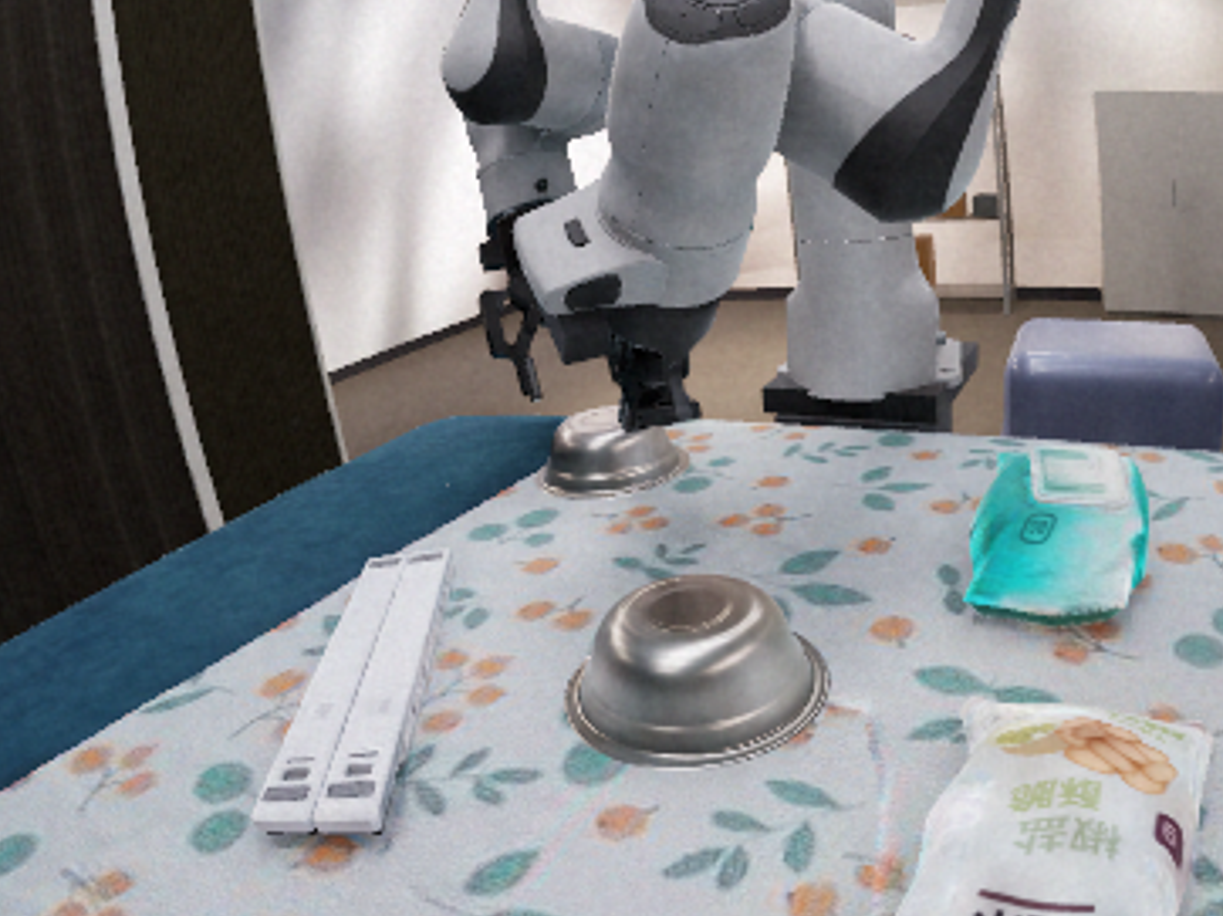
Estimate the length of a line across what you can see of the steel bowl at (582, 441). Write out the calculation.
Real size ≈ 10.5 cm
Edges: (547, 461), (675, 443)
Size in pixels = sqrt((675 - 547)^2 + (461 - 443)^2) = 129 px
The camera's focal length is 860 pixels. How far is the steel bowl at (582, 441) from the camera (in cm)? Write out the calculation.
Depth = focal length * real size / size in pixels = 860 * 10.5 / 129 = 70.0 cm
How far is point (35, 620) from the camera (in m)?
0.944
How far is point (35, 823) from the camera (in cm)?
35.6
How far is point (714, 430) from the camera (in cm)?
77.9
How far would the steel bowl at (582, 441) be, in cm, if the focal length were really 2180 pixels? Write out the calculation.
Depth = focal length * real size / size in pixels = 2180 * 10.5 / 129 = 177.4 cm
